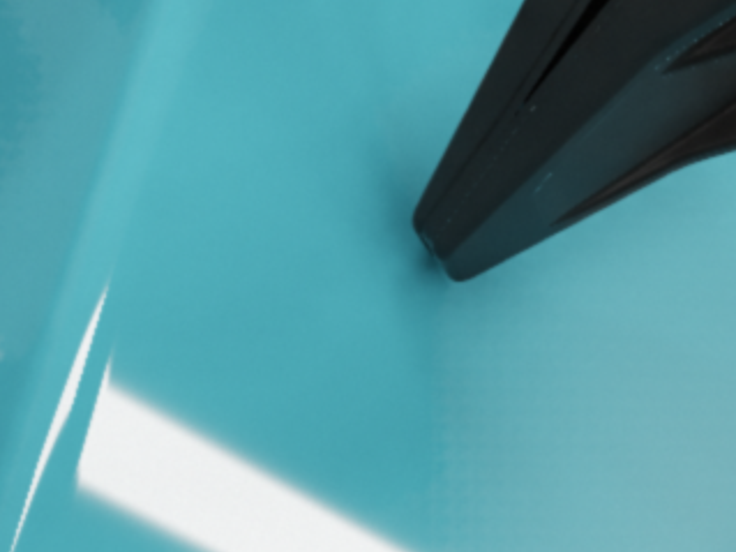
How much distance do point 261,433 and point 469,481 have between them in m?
0.03

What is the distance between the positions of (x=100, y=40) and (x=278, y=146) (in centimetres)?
2.4

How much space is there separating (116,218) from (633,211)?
0.07 metres

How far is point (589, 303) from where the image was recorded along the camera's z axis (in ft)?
0.90

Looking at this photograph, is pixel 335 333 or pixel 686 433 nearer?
pixel 335 333

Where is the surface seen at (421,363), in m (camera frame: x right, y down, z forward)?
(0.006, 0.009, 0.254)

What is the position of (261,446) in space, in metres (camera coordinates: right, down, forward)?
(-0.010, 0.017, 0.237)

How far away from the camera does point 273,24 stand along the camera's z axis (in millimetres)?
261

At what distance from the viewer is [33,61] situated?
0.904ft

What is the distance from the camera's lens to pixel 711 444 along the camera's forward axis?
27.8 cm

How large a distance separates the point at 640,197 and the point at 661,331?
0.02 metres

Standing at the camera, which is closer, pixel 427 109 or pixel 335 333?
pixel 335 333

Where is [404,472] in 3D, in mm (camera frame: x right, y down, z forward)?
(4, 20, 247)

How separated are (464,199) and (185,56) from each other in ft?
0.11

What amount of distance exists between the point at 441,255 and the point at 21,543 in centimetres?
5.8

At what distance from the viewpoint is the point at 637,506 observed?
0.27 m

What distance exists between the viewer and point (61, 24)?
10.82 inches

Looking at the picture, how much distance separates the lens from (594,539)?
260 mm

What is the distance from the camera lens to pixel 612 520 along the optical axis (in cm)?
26.3

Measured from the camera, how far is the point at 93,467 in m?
0.22
